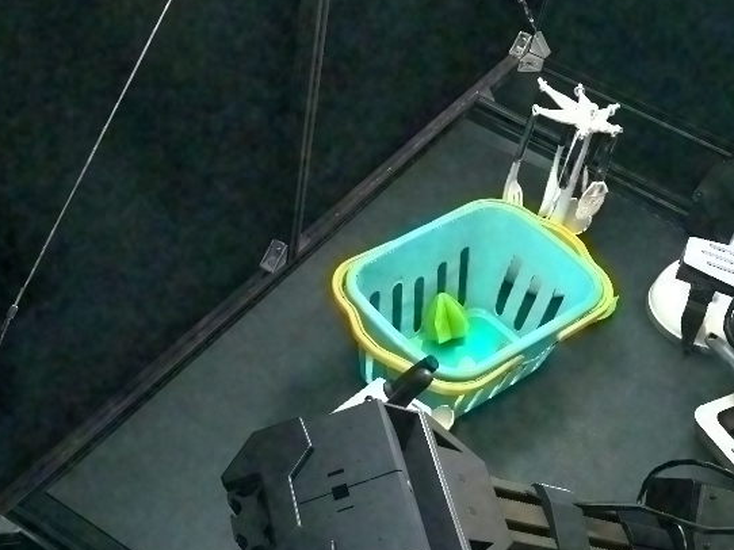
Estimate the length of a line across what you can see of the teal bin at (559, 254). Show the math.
Actual size: about 26.3 cm
Opposite edges: (358, 358), (588, 251)
Apparent size = sqrt((588 - 358)^2 + (358 - 251)^2) = 254 px
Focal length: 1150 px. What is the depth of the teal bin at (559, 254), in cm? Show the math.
Distance = focal length * actual size / apparent size = 1150 * 26.3 / 254 = 119.1 cm
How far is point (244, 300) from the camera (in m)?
1.23
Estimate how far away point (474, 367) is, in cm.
105.8
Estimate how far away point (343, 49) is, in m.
1.19
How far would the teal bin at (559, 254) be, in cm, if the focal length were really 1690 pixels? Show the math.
Distance = focal length * actual size / apparent size = 1690 * 26.3 / 254 = 175.0 cm
